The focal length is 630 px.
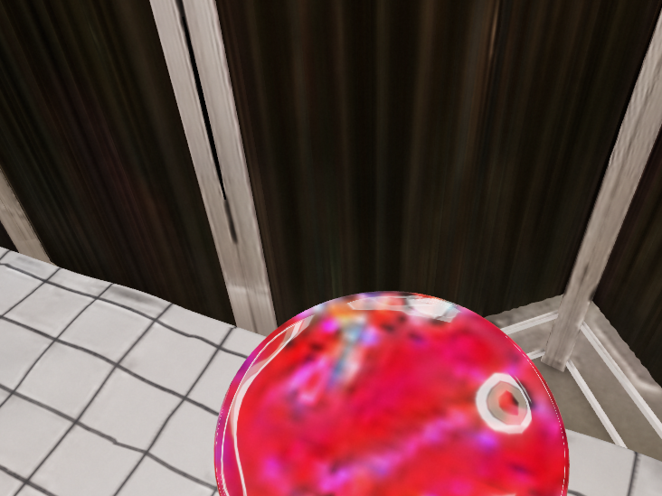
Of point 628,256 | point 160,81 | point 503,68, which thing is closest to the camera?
point 160,81

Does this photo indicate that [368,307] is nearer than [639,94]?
Yes

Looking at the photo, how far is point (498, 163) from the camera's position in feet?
2.566

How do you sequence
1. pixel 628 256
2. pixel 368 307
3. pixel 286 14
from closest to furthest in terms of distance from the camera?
pixel 368 307, pixel 286 14, pixel 628 256

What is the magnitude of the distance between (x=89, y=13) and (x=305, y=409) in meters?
0.572

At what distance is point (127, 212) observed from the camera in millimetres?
831

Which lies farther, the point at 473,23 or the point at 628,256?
the point at 628,256

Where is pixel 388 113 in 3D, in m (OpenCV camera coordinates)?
(0.060, -0.142, 0.664)

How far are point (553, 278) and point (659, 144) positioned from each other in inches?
11.50

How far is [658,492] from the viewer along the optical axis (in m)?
0.314

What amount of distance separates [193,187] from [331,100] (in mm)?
184

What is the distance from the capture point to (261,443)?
0.129 m

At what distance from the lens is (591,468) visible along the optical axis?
32.5 centimetres

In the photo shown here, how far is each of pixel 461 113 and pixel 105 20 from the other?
0.378 meters

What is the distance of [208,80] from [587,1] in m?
0.403

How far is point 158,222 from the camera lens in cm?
79.6

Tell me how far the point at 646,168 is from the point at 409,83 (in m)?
0.391

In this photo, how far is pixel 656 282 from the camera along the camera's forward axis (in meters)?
0.869

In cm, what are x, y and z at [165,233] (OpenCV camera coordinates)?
(-21.3, -1.9, 80.8)

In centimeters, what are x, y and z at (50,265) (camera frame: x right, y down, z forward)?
(-19.8, 1.2, 44.5)

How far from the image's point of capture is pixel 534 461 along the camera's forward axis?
0.123 metres

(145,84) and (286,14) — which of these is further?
(145,84)

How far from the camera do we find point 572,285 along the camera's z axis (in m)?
1.041
